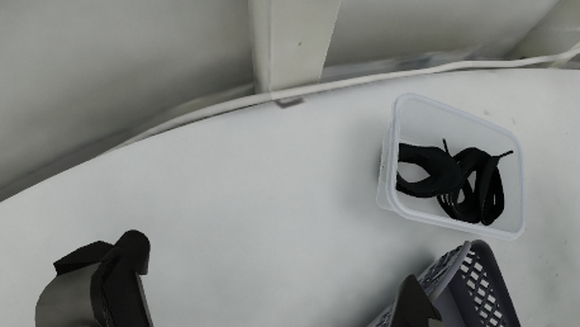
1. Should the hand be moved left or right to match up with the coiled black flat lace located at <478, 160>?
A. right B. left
A. right
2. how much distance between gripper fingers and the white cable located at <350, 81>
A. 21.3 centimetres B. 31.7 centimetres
A. 21.3 centimetres
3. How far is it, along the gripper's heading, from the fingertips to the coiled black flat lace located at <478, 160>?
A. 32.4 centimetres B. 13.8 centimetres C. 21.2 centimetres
B. 13.8 centimetres
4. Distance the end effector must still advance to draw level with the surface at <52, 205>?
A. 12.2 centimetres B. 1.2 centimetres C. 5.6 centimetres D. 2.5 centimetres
A. 12.2 centimetres
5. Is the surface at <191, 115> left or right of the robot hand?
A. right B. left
B. left
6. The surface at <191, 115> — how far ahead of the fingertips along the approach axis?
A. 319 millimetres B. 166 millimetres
B. 166 millimetres
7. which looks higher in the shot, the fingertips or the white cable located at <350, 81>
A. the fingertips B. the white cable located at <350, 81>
B. the white cable located at <350, 81>
